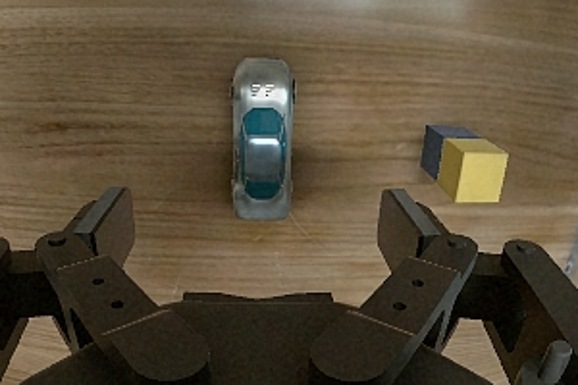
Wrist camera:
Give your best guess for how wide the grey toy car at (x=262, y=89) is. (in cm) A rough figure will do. approx. 3 cm
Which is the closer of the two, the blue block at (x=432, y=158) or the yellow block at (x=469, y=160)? the yellow block
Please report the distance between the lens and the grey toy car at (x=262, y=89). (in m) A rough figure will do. approx. 0.22 m
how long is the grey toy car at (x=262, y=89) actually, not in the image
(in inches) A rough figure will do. approx. 3 in
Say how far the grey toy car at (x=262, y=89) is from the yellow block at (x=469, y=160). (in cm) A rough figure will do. approx. 11 cm
